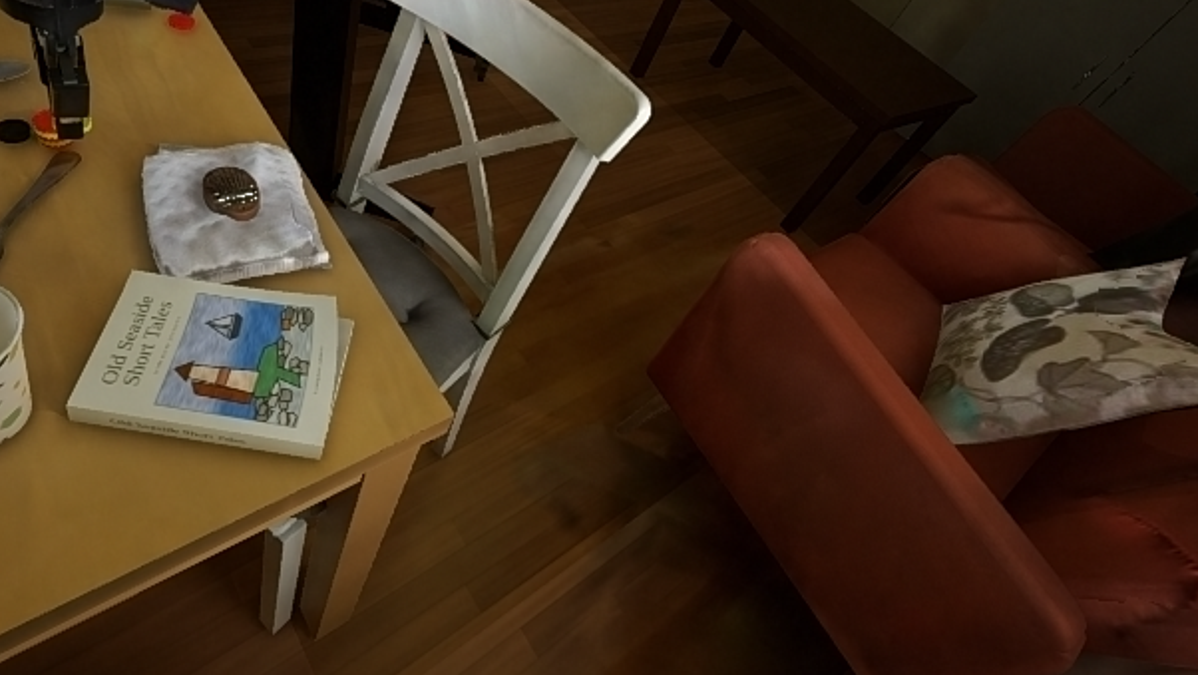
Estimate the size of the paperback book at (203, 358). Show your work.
True size ≈ 19.6 cm
Edge pixels: (97, 342), (339, 380)
Size in the image = √((339 − 97)² + (380 − 342)²) = 245 px
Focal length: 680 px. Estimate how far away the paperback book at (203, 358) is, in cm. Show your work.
Depth = focal length × true size ÷ size in the image = 680 × 19.6 ÷ 245 = 54.4 cm
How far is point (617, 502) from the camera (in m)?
1.446
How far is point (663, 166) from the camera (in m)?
2.328
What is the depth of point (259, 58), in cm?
208.8
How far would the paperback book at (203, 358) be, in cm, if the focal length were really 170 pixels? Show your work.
Depth = focal length × true size ÷ size in the image = 170 × 19.6 ÷ 245 = 13.6 cm
